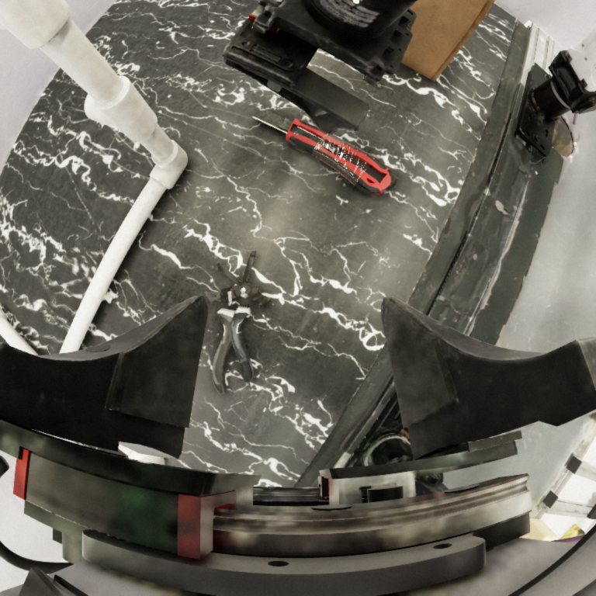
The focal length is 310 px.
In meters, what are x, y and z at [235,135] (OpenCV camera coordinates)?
(-0.079, -0.205, 0.345)

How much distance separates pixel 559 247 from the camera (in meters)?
0.36

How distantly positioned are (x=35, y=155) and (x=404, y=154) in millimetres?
575

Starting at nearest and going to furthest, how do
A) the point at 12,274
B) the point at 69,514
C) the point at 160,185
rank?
the point at 69,514 < the point at 160,185 < the point at 12,274

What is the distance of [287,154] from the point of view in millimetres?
348

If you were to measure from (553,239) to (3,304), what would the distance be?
0.92m

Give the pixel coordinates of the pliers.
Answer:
[220,360]

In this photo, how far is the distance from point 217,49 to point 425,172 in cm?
34.6

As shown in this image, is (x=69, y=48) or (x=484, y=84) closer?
(x=69, y=48)

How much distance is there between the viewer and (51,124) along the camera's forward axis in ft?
1.09

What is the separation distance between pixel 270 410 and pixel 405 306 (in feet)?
0.96

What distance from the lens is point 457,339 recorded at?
9.0 centimetres

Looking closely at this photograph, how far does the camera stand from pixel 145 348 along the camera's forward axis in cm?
9.0

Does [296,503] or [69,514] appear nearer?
[69,514]

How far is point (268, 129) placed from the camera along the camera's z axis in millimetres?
345

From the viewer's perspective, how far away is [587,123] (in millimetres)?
344

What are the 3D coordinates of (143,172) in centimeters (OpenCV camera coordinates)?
(-20.4, -16.5, 34.6)

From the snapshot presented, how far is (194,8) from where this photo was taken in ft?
1.06
